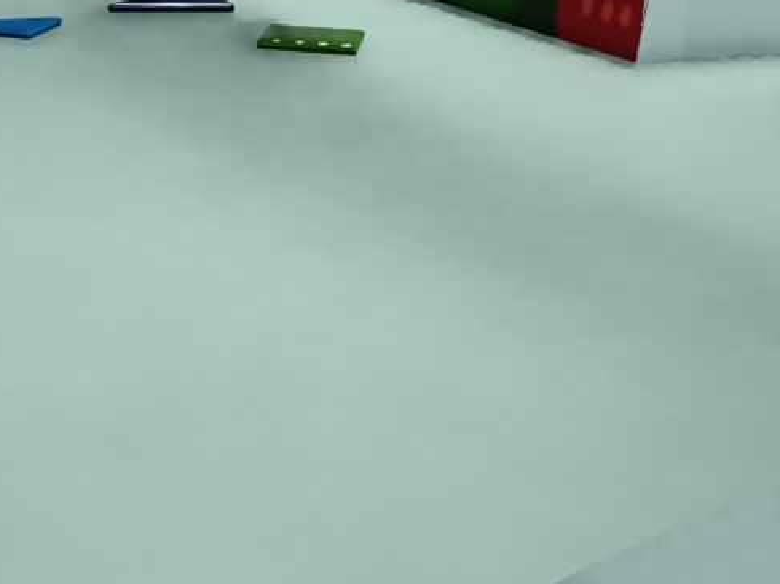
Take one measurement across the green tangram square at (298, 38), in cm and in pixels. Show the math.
True size: about 3.0 cm
Edge pixels: (261, 36), (361, 43)
Apparent size = sqrt((361 - 261)^2 + (43 - 36)^2) = 100 px
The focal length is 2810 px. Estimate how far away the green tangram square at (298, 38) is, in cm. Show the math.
Depth = focal length * true size / apparent size = 2810 * 3.0 / 100 = 84.3 cm
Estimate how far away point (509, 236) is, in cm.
62.9
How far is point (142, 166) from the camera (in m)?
0.677
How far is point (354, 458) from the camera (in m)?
0.476
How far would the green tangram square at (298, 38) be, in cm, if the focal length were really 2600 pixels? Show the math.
Depth = focal length * true size / apparent size = 2600 * 3.0 / 100 = 78.0 cm
